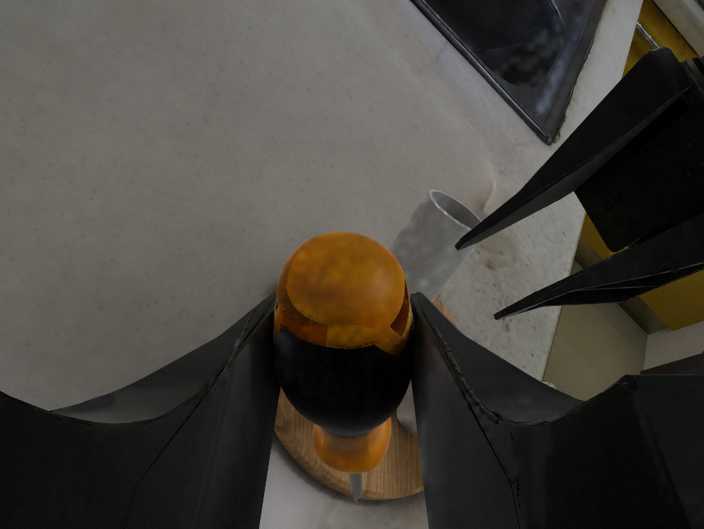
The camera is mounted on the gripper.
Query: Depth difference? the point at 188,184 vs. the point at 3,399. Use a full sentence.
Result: Along the depth axis, the point at 188,184 lies beyond the point at 3,399 by 0.385m.
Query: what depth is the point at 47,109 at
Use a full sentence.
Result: The point at 47,109 sits 0.390m from the camera.
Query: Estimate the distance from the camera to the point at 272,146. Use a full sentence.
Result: From the viewpoint of this photo, the point at 272,146 is 0.485m away.
